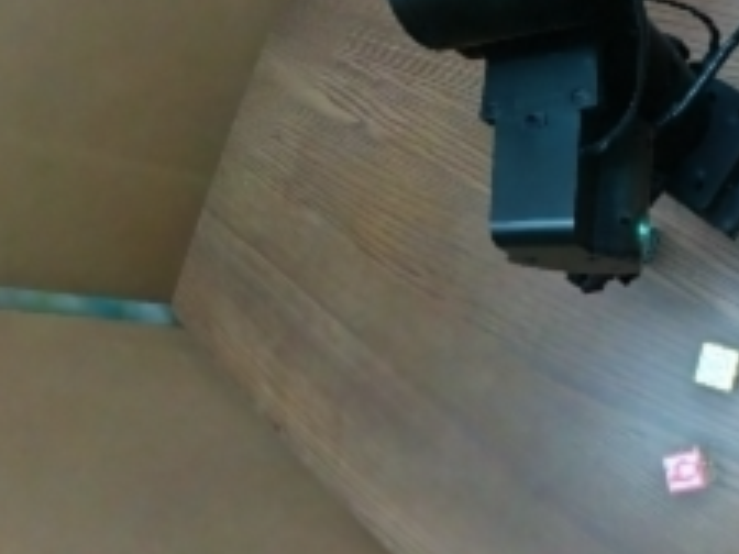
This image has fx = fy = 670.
What depth would a depth sensor at the camera report for the point at (328,146)? Answer in metres. A rough figure will do. Return JSON.
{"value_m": 0.80}
nearer the camera? the point at (94,450) or the point at (668,219)
Return JSON.
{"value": "point at (668,219)"}
Is it the case that the point at (598,80) lies farther from the camera than the point at (569,341)? Return JSON.
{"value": false}
Tell me the distance from the viewpoint to the point at (219,410). Answer in metres. A rough figure will do. Return JSON.
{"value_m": 0.82}
